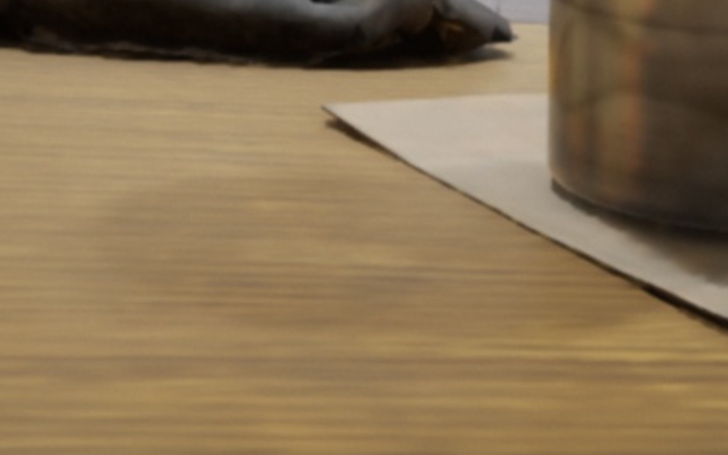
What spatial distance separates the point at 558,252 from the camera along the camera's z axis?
0.274m

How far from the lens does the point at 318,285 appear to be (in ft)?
0.809

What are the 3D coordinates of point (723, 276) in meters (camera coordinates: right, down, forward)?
(0.058, 0.008, 0.263)

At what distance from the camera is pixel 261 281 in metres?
0.246

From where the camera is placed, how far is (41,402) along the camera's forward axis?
195mm

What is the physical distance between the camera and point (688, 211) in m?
0.285

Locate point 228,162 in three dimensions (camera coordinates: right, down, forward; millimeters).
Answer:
(-26, -13, 317)

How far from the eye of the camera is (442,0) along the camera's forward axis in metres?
0.437

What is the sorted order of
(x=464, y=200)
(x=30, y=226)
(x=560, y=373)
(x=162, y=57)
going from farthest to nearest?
(x=162, y=57), (x=464, y=200), (x=30, y=226), (x=560, y=373)

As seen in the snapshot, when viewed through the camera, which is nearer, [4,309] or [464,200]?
[4,309]

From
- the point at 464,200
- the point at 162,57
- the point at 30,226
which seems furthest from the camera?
the point at 162,57

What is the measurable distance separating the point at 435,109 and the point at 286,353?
0.158m

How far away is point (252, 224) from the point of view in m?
0.276

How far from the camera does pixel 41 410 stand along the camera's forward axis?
7.60 inches

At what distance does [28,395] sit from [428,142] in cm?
15.8

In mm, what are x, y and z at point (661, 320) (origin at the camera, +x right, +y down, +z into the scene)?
(44, 14, 243)

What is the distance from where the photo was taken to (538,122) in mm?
365

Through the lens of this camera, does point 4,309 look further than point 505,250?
No

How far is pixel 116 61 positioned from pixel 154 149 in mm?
94

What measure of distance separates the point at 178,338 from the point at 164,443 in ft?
0.114

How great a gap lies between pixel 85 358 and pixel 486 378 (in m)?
0.052

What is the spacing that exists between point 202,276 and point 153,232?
0.024 metres
